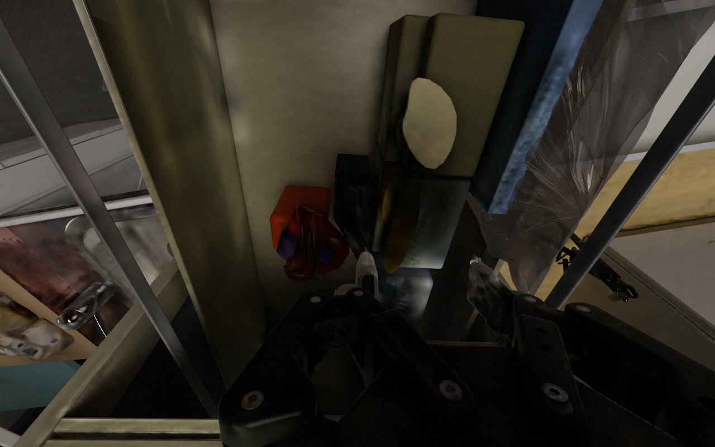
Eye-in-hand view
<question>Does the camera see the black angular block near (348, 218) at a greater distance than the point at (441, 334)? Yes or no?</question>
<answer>no</answer>
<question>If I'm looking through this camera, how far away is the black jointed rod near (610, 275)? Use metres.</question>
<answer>0.430 m.</answer>
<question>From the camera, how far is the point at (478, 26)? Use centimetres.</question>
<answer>That's 19.9 cm.</answer>
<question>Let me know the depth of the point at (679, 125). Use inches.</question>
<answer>Estimated at 5.0 in.</answer>
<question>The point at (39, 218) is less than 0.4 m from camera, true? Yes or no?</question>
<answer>no</answer>
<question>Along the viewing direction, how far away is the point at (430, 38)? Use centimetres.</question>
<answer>It's 20.6 cm away.</answer>
